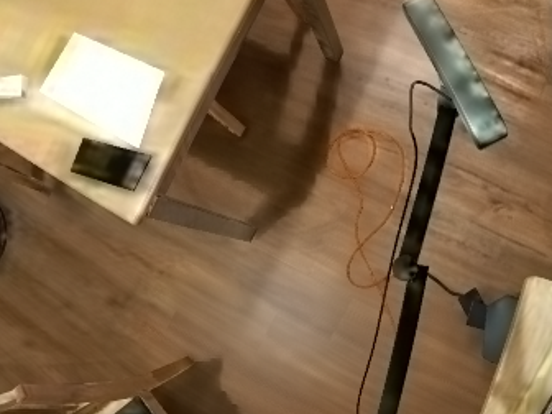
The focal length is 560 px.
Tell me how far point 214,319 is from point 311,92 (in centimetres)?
83.0

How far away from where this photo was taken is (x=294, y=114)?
73.68 inches

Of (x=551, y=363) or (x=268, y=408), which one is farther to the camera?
(x=268, y=408)

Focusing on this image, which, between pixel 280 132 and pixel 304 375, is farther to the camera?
pixel 280 132

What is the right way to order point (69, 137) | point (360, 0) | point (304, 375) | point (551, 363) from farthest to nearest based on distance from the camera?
point (360, 0) > point (304, 375) > point (69, 137) > point (551, 363)

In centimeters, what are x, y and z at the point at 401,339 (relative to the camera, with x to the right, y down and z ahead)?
(14.4, 15.3, 62.3)

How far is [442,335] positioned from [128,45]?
123.5 cm

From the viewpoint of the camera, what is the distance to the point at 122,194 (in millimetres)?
1123

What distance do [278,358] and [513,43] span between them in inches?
51.11

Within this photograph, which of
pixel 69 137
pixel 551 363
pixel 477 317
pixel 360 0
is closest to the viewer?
pixel 551 363

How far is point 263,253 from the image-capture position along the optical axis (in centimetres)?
183.6

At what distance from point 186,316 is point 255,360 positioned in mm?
282

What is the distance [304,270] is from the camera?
179.5cm

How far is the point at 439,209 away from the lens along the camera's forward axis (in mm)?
1713

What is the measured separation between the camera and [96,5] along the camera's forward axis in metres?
1.21

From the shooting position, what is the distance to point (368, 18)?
184.9 centimetres

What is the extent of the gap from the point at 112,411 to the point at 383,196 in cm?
103.9

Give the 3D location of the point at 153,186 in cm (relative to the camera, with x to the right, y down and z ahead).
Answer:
(-24.7, -4.0, 111.3)

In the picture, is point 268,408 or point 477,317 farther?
point 268,408

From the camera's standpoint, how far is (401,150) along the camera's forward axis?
1758 mm

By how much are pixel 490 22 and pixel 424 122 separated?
1.408 ft

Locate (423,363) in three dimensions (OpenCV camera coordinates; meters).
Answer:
(0.458, 0.492, 1.663)

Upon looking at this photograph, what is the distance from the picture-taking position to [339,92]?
6.044 ft
